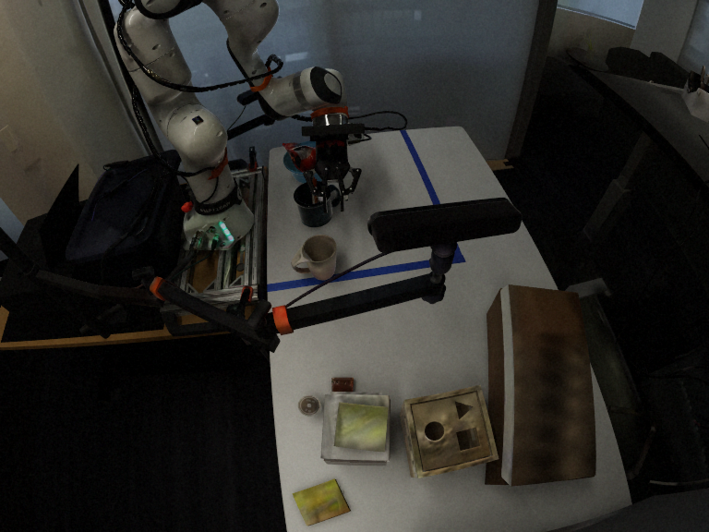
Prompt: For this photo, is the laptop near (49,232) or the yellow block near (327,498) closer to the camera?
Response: The yellow block

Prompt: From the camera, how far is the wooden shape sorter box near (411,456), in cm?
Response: 55 cm

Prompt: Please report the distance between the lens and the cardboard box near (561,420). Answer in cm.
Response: 51 cm

